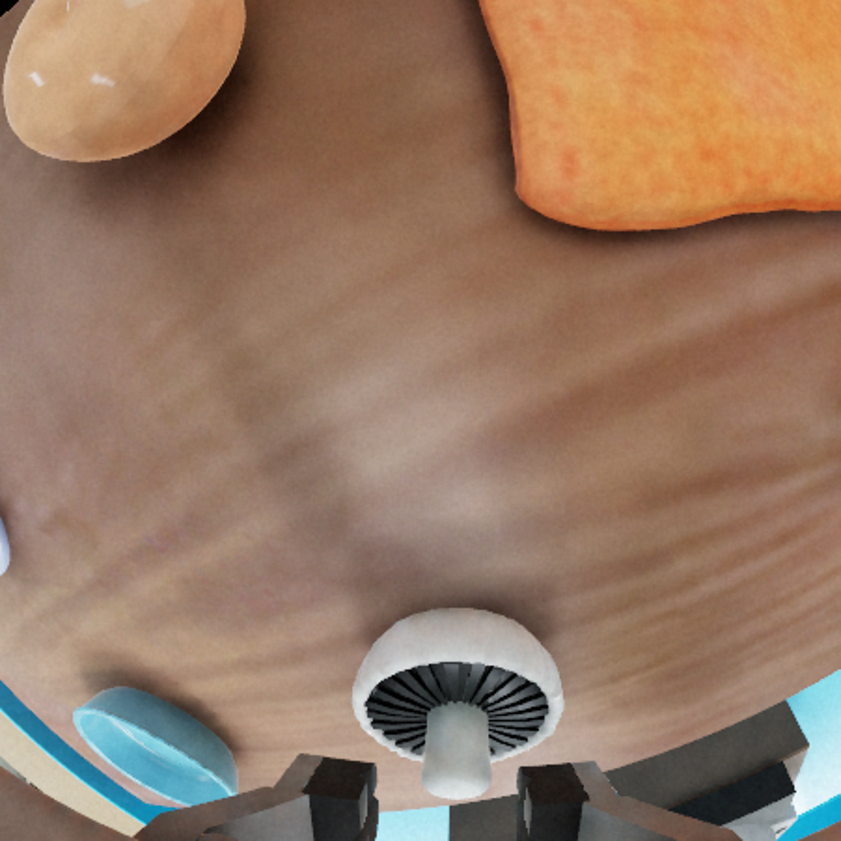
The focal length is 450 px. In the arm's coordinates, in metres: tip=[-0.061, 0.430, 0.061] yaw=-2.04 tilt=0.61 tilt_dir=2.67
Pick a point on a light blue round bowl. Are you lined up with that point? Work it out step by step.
Light blue round bowl: pixel (150, 733)
Going straight down, the gripper lands at: (449, 714)
Gap right in the image ≈ -0.095 m
Gap up in the image ≈ -0.034 m
Image right, in the arm's axes = (cos(yaw), sin(yaw)) = (cos(-2.04), sin(-2.04)) = (-0.452, -0.892)
Image up, in the arm's axes = (-sin(yaw), cos(yaw)) = (0.892, -0.452)
Move = gap right × image right + gap up × image up = -0.095 × (-0.452, -0.892) + (-0.034) × (0.892, -0.452) = (0.013, 0.100) m
Target = tip + move = (-0.061, 0.430) + (0.013, 0.100) = (-0.048, 0.530) m
Distance to move = √(0.013² + 0.100²) = 0.101 m
Lined up (within 0.02 m)? 0.101 ≥ 0.02, so no
